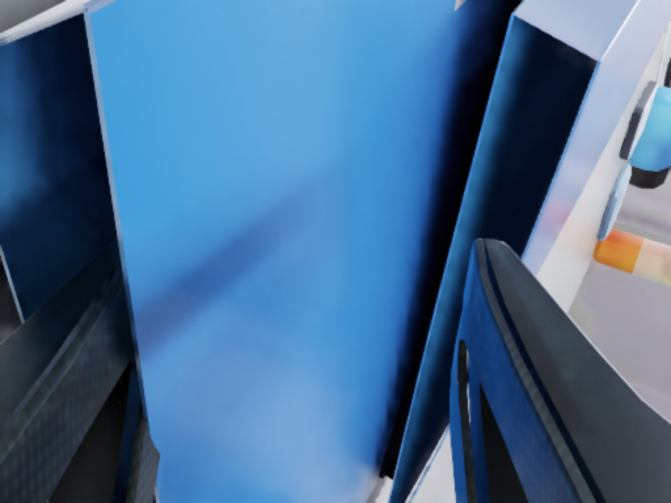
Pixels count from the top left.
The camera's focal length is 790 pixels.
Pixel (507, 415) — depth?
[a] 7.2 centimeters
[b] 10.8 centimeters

a

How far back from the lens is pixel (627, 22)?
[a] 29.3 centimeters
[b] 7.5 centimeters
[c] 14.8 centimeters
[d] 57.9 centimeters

c

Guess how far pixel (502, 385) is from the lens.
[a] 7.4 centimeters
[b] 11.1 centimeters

a

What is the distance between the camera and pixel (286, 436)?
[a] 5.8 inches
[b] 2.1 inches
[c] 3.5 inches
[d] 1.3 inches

a

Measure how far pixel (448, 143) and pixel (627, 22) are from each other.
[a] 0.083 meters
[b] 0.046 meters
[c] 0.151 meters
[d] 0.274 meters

b

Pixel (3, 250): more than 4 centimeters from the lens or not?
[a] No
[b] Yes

b

